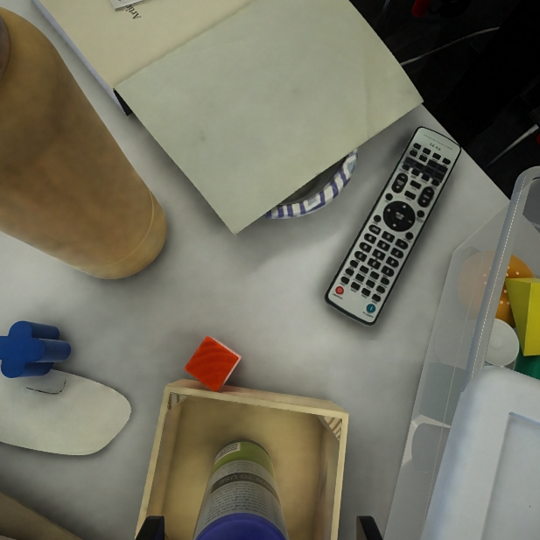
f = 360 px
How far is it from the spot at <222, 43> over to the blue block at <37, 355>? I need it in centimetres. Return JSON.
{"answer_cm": 31.7}
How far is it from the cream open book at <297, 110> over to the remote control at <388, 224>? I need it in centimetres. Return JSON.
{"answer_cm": 13.3}
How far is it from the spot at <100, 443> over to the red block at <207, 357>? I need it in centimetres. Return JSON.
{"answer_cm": 12.8}
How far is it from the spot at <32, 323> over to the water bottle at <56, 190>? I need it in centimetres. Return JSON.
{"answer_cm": 15.8}
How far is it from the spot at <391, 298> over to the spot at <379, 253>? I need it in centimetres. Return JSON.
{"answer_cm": 4.6}
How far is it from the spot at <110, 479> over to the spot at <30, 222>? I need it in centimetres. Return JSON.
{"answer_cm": 22.2}
